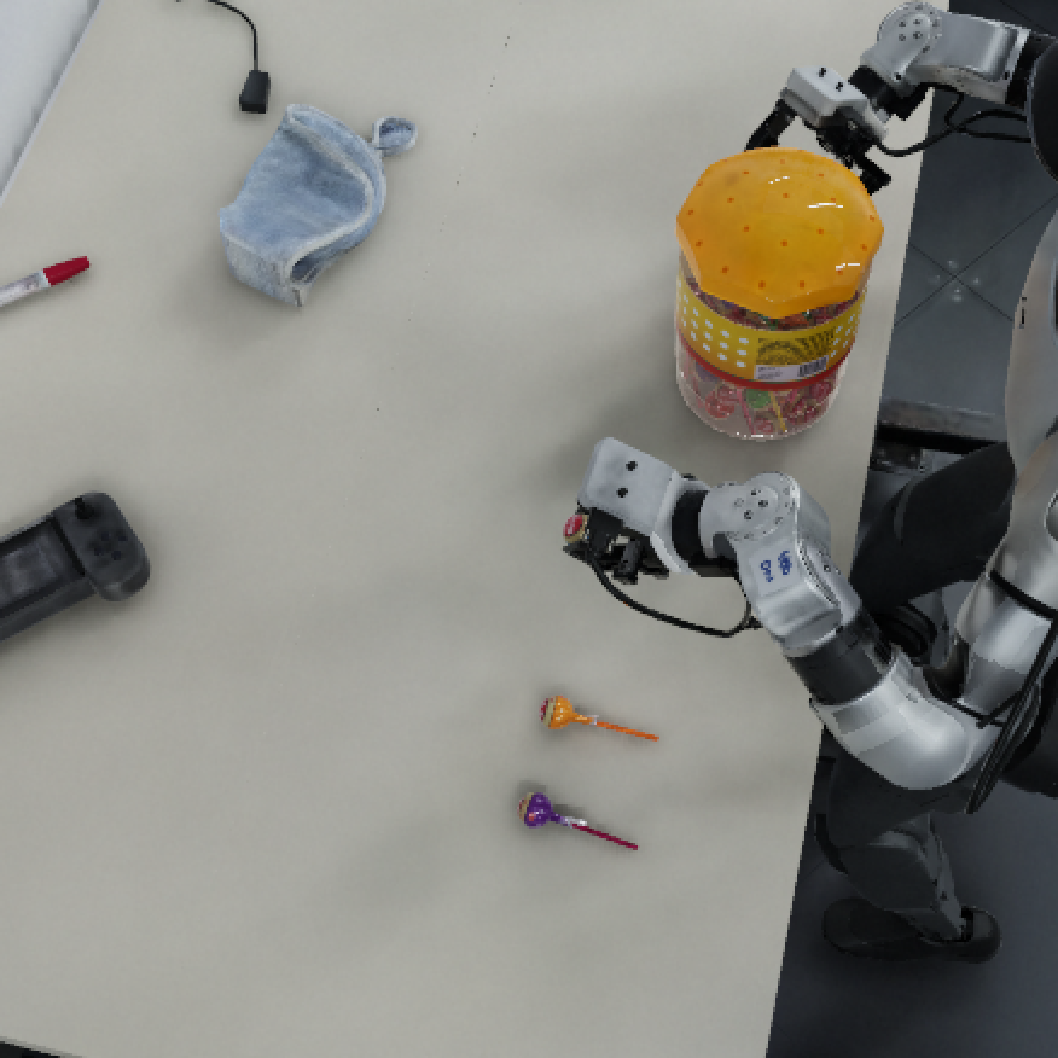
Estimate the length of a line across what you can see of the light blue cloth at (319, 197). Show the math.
Real span ≈ 12.7 cm
Edge pixels: (257, 157), (371, 231)
Span in pixels = √((371 − 257)² + (231 − 157)²) = 136 px
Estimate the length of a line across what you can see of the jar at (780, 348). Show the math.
Real span ≈ 13.4 cm
Edge pixels: (676, 338), (847, 355)
Span in pixels = √((847 − 676)² + (355 − 338)²) = 172 px
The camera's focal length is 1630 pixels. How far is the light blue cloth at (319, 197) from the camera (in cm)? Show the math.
Distance = focal length × real span / span in pixels = 1630 × 12.7 / 136 = 152.2 cm
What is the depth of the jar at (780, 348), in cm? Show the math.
Distance = focal length × real span / span in pixels = 1630 × 13.4 / 172 = 127.0 cm
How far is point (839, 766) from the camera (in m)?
1.540
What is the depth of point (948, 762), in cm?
104.5
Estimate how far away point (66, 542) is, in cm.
129.4
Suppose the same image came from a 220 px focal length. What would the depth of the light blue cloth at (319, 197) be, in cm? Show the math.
Distance = focal length × real span / span in pixels = 220 × 12.7 / 136 = 20.5 cm
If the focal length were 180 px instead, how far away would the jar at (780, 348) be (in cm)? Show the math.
Distance = focal length × real span / span in pixels = 180 × 13.4 / 172 = 14.0 cm
